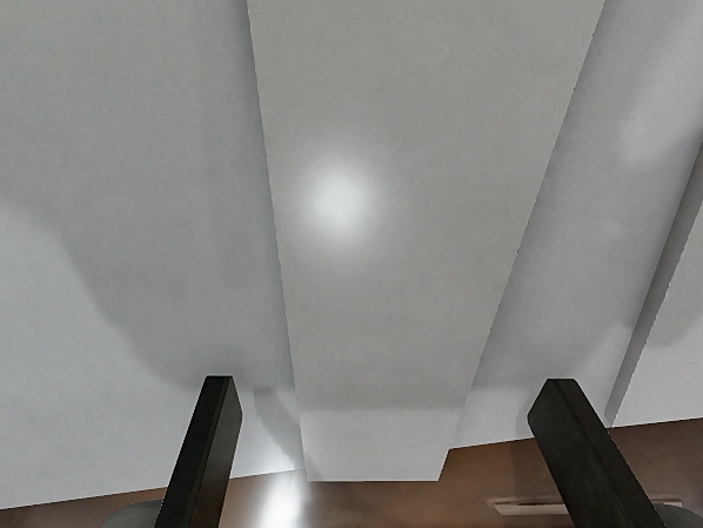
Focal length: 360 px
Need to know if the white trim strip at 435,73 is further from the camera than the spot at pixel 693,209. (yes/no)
no
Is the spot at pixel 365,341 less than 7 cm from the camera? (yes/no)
no
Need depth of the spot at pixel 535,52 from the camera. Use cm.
5.6 cm, roughly.
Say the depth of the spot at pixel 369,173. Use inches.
I'd say 2.7 in.
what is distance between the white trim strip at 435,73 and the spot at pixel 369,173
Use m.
My estimate is 0.021 m.
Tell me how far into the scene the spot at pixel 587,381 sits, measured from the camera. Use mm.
The camera is 123 mm from the spot at pixel 587,381.
